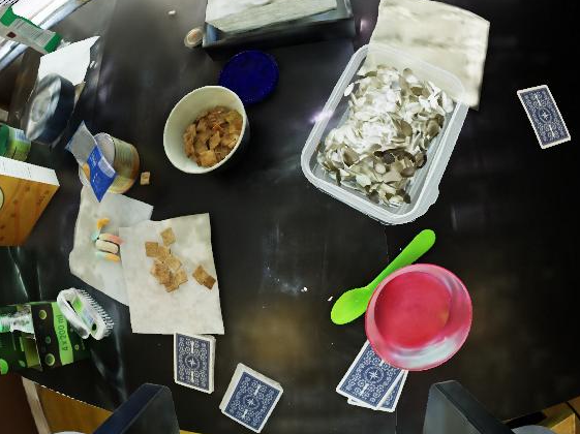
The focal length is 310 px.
Depth order question: does the pink bowl seen at (408, 317) come after the serviette seen at (190, 230) going away from the camera?
=> no
I want to know how far the scrub brush seen at (83, 328) is from the camera. Reply in plain English.
=> Measured from the camera, the scrub brush seen at (83, 328) is 38.8 cm away.
Tell me the distance from the viewpoint to pixel (84, 67). Reply in plain English.
=> From the viewpoint of this photo, pixel (84, 67) is 51.3 cm away.
